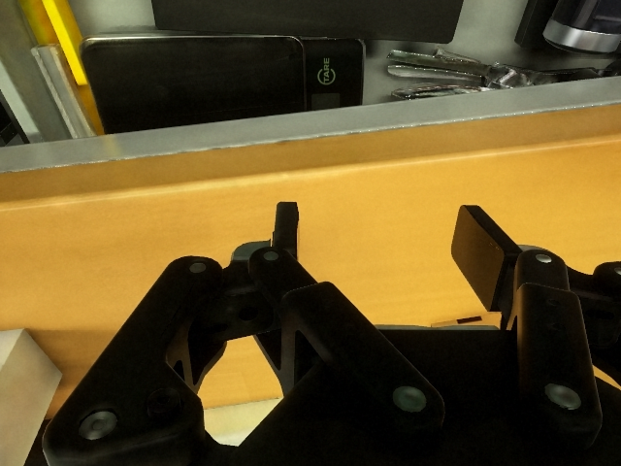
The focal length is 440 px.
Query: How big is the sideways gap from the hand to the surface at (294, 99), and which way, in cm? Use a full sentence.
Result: Measured sideways from the fingers, the position of the surface at (294, 99) is 2.9 cm left.
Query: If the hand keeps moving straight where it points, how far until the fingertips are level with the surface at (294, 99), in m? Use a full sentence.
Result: The forward offset of the surface at (294, 99) from the gripper's fingertips along the gripper's axis is 0.189 m.
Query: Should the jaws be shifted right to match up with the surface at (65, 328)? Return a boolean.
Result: false
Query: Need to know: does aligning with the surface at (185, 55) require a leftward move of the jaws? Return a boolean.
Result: true
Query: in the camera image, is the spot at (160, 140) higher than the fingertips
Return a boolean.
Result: True.
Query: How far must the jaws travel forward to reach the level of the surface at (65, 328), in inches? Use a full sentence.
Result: The fingertips would draw even with the surface at (65, 328) after a forward move of 3.3 in.
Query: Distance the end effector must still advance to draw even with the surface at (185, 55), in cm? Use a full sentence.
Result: The forward distance from the fingertips along the gripper's axis to the surface at (185, 55) is 18.2 cm.
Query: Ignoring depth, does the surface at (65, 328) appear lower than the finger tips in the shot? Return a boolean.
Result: True.
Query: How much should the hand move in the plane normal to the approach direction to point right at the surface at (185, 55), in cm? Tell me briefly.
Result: You'd move 10.4 cm left and 4.0 cm up.
